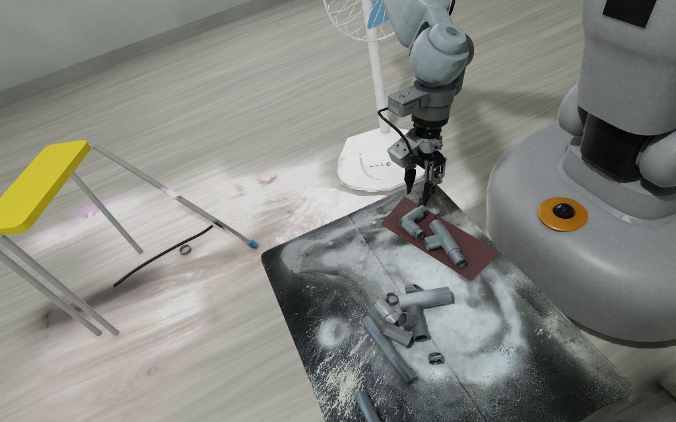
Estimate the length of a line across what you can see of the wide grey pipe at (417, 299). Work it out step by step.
True size ≈ 9.8 cm
Edge pixels: (398, 303), (450, 294)
Size in the image = √((450 − 398)² + (303 − 294)²) = 53 px
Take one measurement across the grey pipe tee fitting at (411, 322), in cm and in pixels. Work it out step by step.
True size ≈ 6.5 cm
Edge pixels: (407, 307), (417, 342)
Size in the image = √((417 − 407)² + (342 − 307)²) = 36 px
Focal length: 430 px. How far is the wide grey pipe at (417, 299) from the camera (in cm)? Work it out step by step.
Depth = focal length × true size ÷ size in the image = 430 × 9.8 ÷ 53 = 79.5 cm
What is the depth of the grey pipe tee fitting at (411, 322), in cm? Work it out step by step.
Depth = focal length × true size ÷ size in the image = 430 × 6.5 ÷ 36 = 77.6 cm
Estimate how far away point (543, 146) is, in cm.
105.6
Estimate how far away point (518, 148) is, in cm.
108.2
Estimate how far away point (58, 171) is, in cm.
101.9
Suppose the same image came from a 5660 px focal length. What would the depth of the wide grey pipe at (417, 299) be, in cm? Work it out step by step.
Depth = focal length × true size ÷ size in the image = 5660 × 9.8 ÷ 53 = 1046.6 cm
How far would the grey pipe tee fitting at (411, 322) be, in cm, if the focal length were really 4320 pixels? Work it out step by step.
Depth = focal length × true size ÷ size in the image = 4320 × 6.5 ÷ 36 = 780.0 cm
